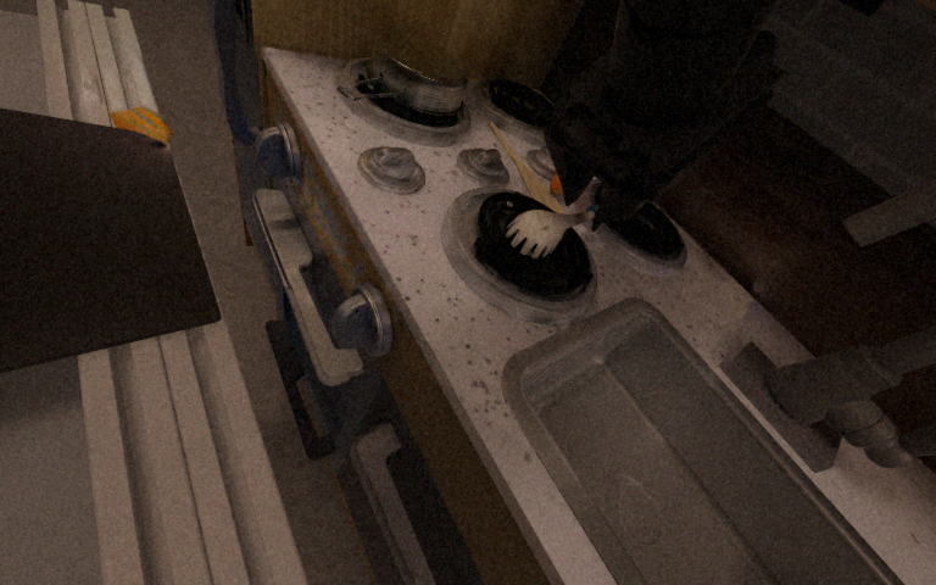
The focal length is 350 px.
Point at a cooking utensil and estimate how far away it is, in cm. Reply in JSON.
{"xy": [538, 224], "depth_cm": 23.6}
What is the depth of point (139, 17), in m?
1.261
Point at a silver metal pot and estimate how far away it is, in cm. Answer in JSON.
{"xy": [400, 56], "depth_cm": 29.7}
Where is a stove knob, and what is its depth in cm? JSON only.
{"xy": [402, 159], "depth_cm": 27.0}
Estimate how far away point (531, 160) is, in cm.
37.6
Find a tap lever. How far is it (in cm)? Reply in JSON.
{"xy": [914, 439], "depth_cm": 22.7}
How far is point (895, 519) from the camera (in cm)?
25.9
